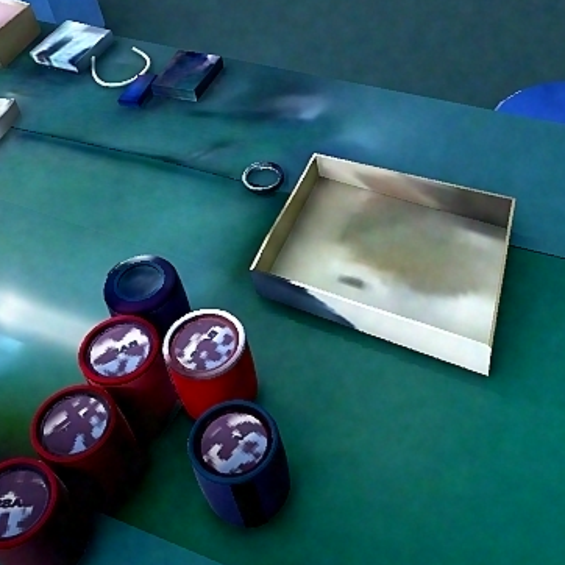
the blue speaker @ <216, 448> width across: 76mm
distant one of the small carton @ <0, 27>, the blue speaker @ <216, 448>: the small carton
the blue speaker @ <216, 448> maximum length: 112mm
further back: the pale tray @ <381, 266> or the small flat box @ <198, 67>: the small flat box
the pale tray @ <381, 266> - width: 253mm
